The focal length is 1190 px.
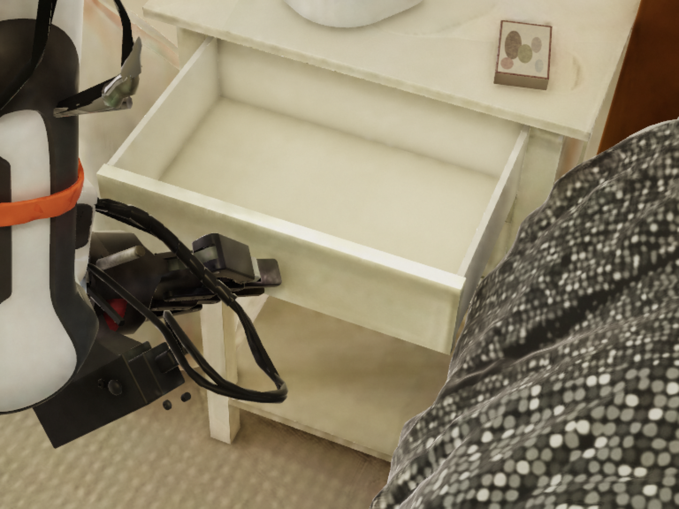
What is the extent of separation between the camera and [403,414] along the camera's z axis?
1448 millimetres

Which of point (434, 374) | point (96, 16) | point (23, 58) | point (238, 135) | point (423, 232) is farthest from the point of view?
point (434, 374)

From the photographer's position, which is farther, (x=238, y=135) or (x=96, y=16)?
(x=96, y=16)

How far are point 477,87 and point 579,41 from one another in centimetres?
11.3

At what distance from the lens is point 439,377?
1487mm

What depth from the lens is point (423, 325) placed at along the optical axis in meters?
0.908

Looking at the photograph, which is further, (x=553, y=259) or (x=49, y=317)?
(x=553, y=259)

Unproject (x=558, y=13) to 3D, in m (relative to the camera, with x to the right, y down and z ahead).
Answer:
(0.193, -0.212, 1.043)

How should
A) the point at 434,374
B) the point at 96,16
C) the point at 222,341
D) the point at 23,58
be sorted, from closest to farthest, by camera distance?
1. the point at 23,58
2. the point at 96,16
3. the point at 222,341
4. the point at 434,374

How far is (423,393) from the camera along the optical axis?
1470 millimetres

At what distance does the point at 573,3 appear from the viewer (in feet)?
3.458

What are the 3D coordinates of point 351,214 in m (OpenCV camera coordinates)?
(0.010, -0.034, 1.010)

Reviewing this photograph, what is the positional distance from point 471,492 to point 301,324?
80.8cm

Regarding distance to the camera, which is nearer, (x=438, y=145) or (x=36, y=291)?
(x=36, y=291)

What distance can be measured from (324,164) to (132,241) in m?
0.275

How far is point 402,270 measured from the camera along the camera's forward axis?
87.4 centimetres

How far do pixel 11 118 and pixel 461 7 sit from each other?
0.611 meters

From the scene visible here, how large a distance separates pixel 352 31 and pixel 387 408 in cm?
58.1

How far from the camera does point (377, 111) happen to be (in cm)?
104.7

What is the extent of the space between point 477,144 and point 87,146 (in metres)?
0.506

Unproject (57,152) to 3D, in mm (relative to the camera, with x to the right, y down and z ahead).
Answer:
(-126, -46, 532)

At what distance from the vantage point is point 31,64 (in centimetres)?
47.5

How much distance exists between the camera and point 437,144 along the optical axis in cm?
104.7
